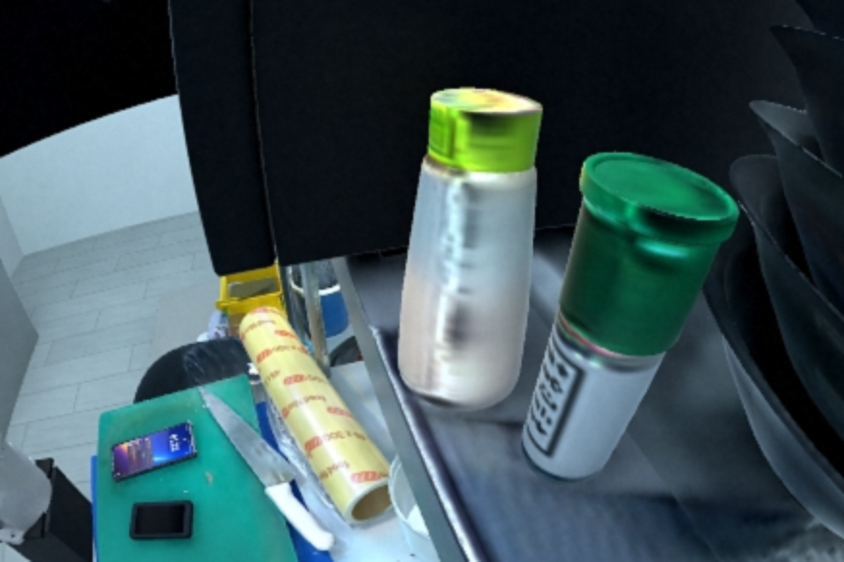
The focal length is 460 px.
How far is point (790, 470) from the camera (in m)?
0.082
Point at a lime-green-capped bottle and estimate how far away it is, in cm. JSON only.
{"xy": [458, 373], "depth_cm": 12.9}
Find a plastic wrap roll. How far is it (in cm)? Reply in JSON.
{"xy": [319, 449], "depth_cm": 63.6}
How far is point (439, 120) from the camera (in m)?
0.097
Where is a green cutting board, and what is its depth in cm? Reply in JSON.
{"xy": [240, 541], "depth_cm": 57.2}
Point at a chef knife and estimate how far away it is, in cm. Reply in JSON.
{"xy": [286, 501], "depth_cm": 61.9}
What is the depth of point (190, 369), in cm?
126.4
